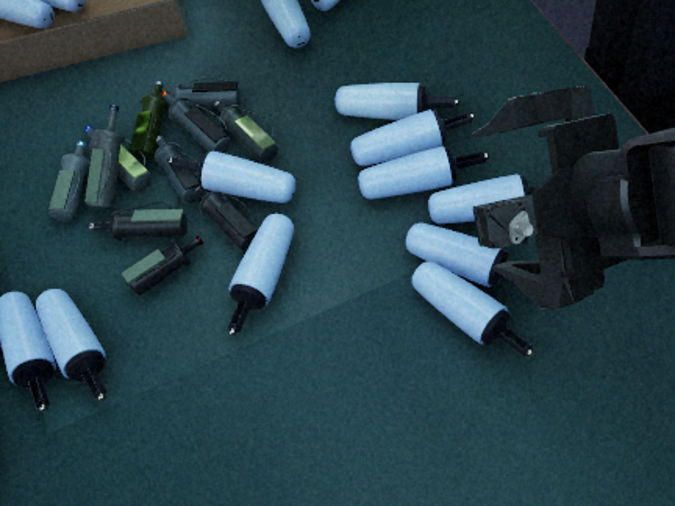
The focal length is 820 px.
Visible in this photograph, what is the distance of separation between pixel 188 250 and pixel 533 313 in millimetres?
342

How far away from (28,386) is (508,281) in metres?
0.454

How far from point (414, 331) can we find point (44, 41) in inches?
22.26

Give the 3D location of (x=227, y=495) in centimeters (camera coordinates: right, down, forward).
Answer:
(-9.3, 20.5, 69.7)

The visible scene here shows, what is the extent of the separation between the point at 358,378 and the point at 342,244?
0.484 ft

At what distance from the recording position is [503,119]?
21.70 inches

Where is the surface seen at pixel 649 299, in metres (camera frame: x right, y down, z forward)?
(0.288, 0.043, 0.741)

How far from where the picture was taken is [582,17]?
2.174 meters

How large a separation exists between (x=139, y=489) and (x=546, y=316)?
0.391 meters

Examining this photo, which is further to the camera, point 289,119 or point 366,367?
point 289,119

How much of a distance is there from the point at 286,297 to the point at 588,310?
0.936 ft

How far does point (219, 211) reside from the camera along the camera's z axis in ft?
2.716

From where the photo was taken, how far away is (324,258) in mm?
814

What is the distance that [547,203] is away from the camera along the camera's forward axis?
1.670ft

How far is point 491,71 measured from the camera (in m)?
0.922

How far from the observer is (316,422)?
2.367 ft

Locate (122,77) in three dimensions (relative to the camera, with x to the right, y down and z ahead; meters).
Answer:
(-0.254, -0.208, 0.992)

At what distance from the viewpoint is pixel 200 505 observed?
696 millimetres

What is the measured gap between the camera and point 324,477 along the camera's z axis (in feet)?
2.276

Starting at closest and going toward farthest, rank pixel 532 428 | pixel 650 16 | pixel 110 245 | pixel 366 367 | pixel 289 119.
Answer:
pixel 532 428
pixel 366 367
pixel 110 245
pixel 289 119
pixel 650 16

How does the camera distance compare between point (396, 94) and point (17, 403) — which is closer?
point (17, 403)

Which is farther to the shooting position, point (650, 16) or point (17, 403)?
point (650, 16)

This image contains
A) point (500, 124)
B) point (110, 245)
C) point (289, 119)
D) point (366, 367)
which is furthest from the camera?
point (289, 119)
